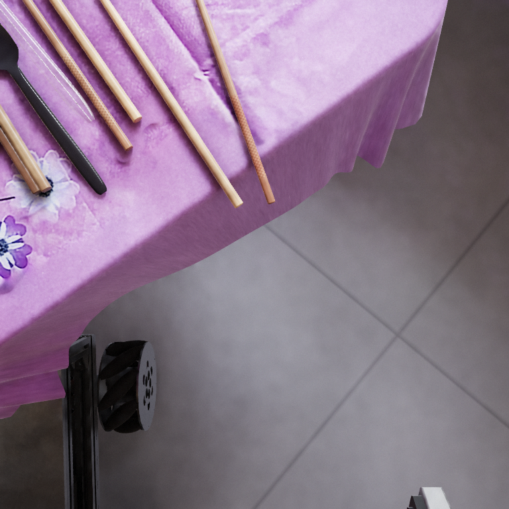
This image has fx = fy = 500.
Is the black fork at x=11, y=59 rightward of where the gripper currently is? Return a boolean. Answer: false
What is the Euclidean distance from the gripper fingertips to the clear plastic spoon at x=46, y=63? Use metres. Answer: 0.352
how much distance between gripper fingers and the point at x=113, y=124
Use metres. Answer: 0.311
